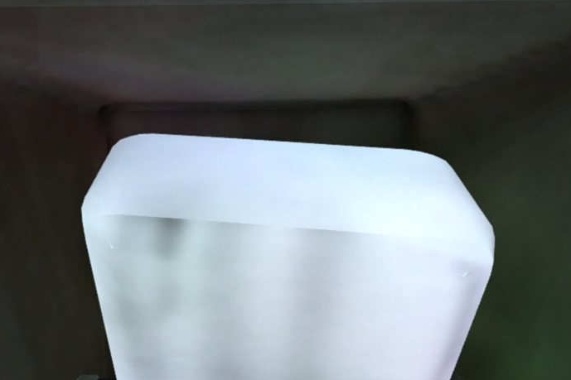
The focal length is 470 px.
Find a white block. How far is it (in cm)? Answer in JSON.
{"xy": [265, 360], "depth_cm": 8.3}
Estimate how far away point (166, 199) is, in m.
0.07
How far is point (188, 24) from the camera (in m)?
0.09
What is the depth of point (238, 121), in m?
0.18
